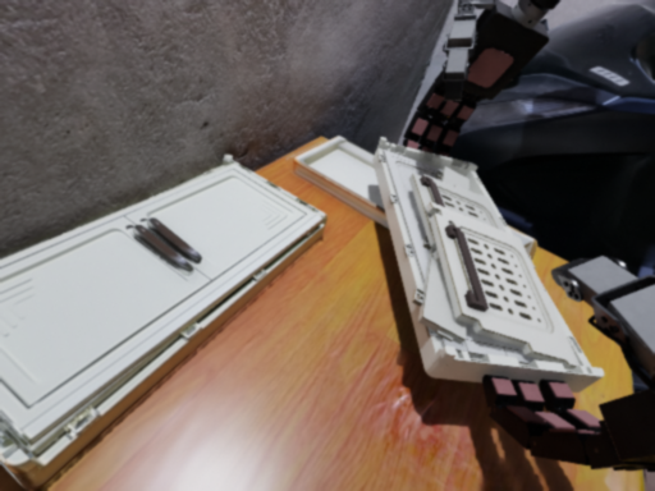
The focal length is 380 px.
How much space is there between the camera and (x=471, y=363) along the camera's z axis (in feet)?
1.362

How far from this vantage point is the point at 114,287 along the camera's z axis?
1.405 feet

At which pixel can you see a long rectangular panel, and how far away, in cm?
(74, 420), 34.0 cm

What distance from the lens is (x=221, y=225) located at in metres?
0.547

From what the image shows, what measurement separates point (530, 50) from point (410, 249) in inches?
15.46

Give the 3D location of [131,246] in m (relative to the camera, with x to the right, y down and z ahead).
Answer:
(-0.244, 0.001, 0.477)

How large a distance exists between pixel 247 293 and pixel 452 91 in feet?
1.409

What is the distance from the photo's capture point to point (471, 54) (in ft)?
1.915

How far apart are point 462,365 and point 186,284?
1.072 ft

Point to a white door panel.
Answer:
(88,274)

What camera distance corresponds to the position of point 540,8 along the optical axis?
0.589 m

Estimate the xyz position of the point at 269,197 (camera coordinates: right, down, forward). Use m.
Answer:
(-0.095, -0.078, 0.625)

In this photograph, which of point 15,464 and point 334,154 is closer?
point 15,464

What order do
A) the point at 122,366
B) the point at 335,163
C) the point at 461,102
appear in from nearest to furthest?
the point at 122,366
the point at 461,102
the point at 335,163

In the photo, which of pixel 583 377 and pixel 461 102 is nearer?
pixel 583 377

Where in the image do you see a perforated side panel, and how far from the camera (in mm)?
(470, 303), 441 mm

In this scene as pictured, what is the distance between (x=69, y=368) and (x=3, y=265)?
156 mm

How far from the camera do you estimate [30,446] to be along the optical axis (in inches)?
12.37

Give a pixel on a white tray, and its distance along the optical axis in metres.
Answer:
(430, 353), 0.431 metres

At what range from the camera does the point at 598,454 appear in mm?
294

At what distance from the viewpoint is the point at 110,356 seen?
0.371 meters
